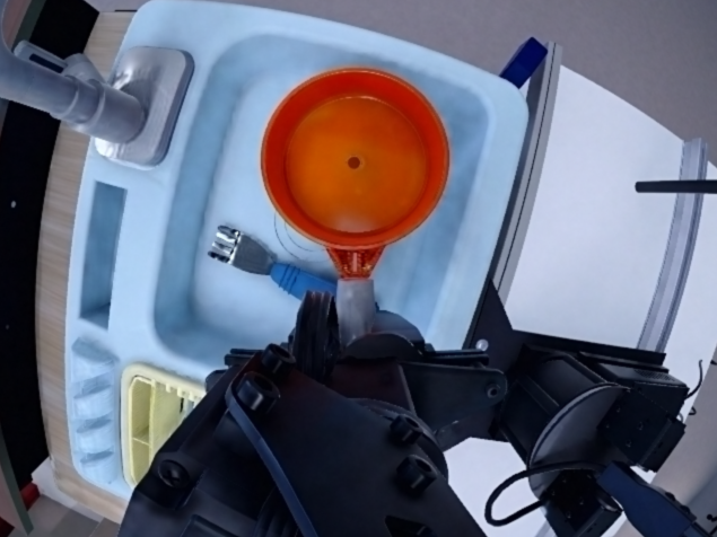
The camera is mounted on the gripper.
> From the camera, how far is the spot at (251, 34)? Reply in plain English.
About 18.3 cm from the camera.
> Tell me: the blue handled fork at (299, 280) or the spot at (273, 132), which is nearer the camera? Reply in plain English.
The spot at (273, 132) is the nearer one.
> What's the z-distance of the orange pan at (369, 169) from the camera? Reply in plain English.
Roughly 19.4 cm.
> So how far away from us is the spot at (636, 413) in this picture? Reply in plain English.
About 16.9 cm.
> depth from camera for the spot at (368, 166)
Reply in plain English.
Around 19.3 cm.
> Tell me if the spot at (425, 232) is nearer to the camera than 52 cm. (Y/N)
Y
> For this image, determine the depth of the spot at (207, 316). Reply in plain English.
I'd estimate 26.4 cm.
